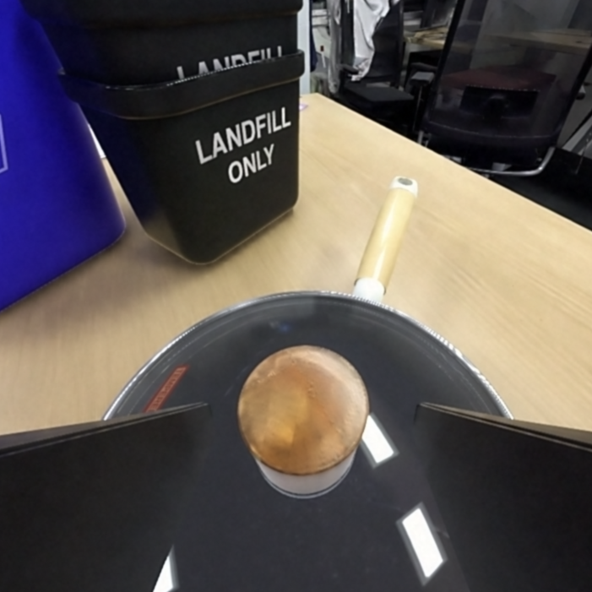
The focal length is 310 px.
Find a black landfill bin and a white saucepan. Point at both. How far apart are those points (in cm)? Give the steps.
Black landfill bin: pixel (215, 16), depth ≈ 20.5 cm
White saucepan: pixel (382, 258), depth ≈ 20.6 cm
Gap across the image ≈ 19.4 cm
Depth gap = 20.6 - 20.5 = 0.1 cm
Straight-line distance = √(gap across the image² + depth gap²) = √(19.4² + 0.1²) = 19.4 cm
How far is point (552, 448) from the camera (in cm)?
4.0
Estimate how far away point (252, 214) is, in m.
0.325
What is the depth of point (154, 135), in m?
0.217
